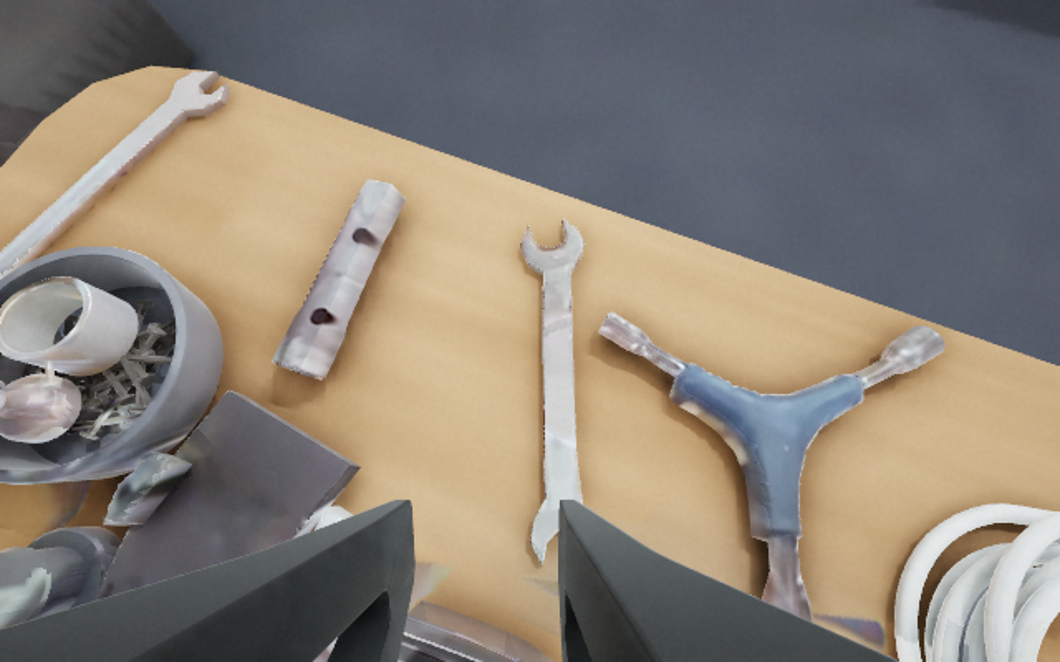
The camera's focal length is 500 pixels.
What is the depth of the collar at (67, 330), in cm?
15.4
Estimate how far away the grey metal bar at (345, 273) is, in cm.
17.5
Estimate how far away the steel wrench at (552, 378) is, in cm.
17.6
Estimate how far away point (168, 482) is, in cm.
15.1
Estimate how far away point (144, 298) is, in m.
0.18
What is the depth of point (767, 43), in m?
0.53
